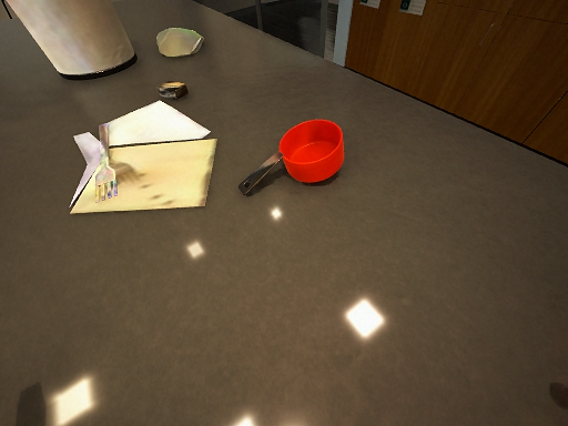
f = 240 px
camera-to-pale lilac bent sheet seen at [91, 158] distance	32.8 centimeters
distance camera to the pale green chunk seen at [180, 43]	55.9 centimeters
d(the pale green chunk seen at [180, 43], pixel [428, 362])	72.9 centimeters
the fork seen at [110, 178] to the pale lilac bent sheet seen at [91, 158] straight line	7.0 centimeters
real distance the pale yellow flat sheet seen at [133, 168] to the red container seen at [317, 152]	24.1 centimeters
